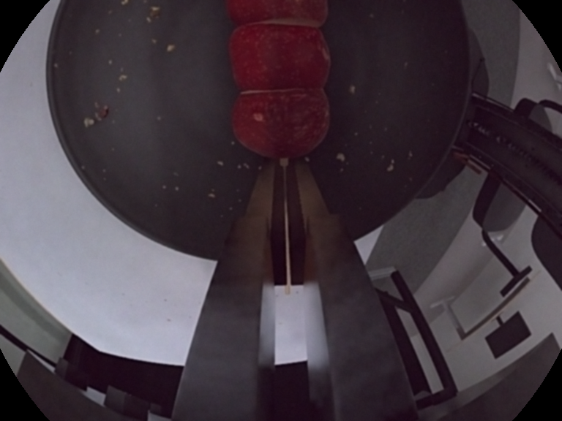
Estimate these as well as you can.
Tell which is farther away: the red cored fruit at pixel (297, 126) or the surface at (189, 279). the surface at (189, 279)
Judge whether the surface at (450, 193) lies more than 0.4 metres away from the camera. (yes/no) yes
